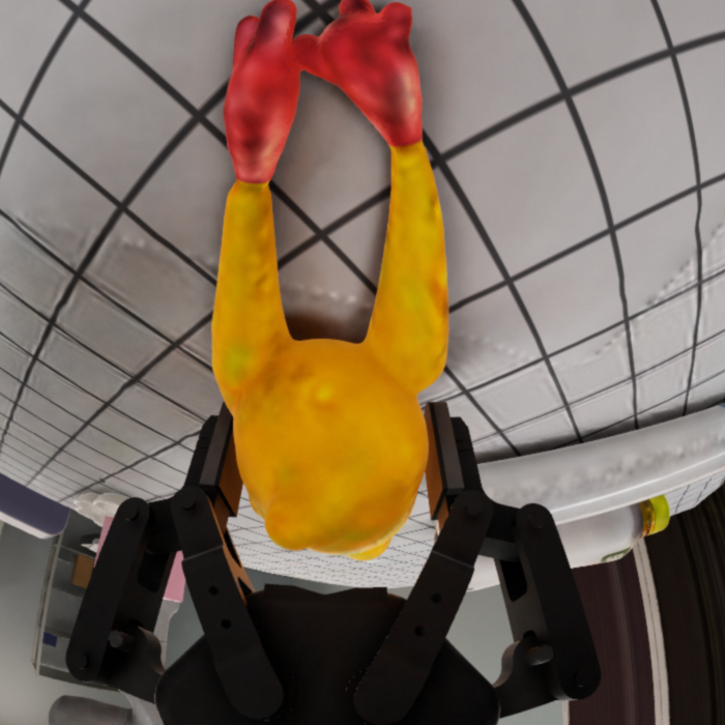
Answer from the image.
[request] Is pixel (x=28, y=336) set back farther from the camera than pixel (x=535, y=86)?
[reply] Yes
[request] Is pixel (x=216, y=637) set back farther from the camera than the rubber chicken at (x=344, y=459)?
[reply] No
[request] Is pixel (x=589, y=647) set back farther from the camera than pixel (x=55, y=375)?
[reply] No
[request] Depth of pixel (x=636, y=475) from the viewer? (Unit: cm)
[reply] About 17.4 centimeters
